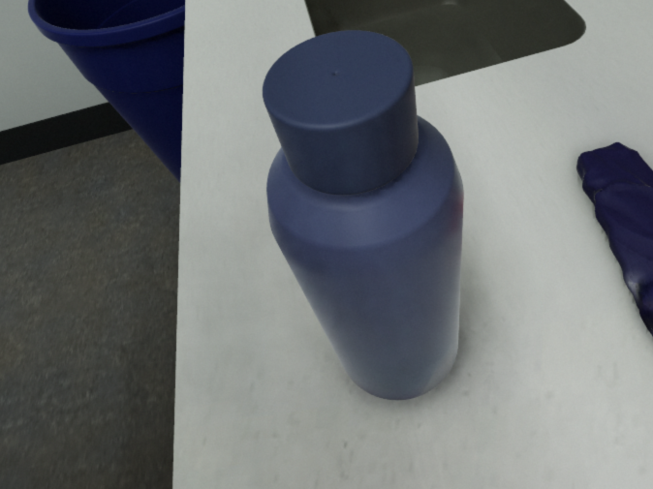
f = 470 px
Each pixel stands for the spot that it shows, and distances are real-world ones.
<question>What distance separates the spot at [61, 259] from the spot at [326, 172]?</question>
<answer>1.69 meters</answer>
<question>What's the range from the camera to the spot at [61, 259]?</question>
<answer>1.59 meters</answer>
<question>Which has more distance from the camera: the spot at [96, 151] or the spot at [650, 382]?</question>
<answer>The spot at [96, 151]</answer>
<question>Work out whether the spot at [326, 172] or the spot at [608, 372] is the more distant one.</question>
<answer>The spot at [608, 372]</answer>
